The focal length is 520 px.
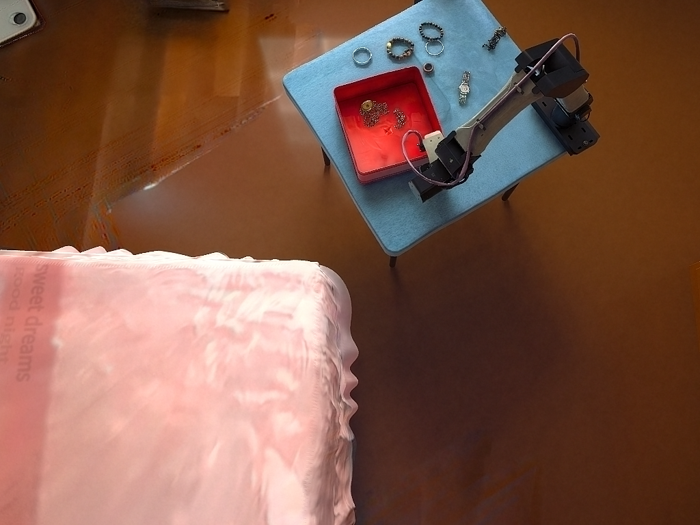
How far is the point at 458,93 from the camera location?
1.411 metres

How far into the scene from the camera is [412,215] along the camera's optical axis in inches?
52.48

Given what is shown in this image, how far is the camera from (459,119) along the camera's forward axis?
54.81 inches

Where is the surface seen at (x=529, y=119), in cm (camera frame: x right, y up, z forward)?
(47.4, 37.8, 138.3)

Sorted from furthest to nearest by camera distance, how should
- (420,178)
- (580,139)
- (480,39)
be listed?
(480,39)
(580,139)
(420,178)

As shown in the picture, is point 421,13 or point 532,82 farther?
point 421,13

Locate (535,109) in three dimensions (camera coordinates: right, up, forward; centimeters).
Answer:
(48.5, 40.1, 136.8)

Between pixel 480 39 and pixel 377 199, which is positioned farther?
pixel 480 39

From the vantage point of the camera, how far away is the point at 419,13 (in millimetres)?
1476

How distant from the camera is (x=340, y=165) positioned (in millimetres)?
1377

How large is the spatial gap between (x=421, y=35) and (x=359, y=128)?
0.328 metres

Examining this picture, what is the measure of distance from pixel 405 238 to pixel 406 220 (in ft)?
0.155

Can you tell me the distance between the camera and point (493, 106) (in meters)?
0.998

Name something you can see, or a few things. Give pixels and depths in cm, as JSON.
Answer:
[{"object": "red box", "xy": [381, 145], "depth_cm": 138.1}, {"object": "bead necklace", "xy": [368, 104], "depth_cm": 139.7}]

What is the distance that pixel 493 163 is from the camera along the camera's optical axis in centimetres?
135.8

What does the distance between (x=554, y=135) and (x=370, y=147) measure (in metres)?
0.483

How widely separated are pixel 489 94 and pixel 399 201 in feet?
1.277

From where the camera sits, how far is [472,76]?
1420 millimetres
